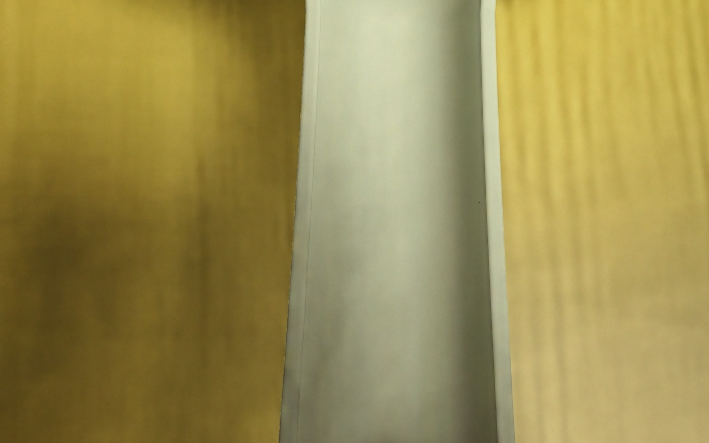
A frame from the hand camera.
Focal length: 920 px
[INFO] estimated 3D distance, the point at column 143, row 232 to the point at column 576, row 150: 9.2cm
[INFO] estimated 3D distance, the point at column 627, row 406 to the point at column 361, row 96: 9.2cm
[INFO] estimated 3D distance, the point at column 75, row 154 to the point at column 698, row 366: 13.6cm
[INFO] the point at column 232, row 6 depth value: 19.8cm
